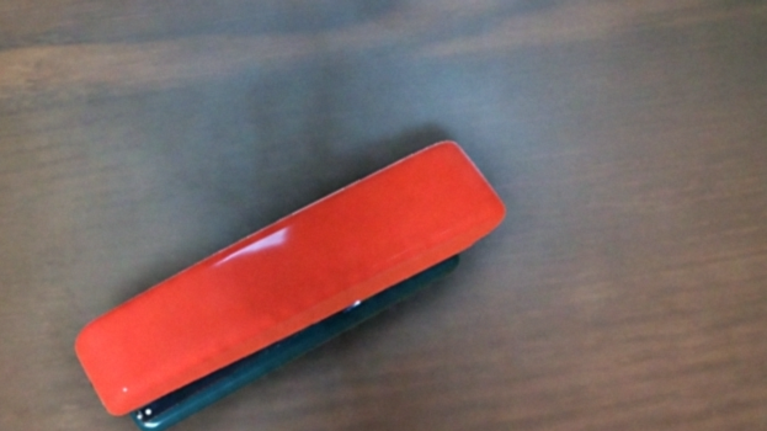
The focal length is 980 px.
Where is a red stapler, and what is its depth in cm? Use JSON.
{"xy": [252, 288], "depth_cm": 21.1}
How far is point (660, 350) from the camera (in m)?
0.244
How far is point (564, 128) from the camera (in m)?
0.269
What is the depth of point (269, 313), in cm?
20.9
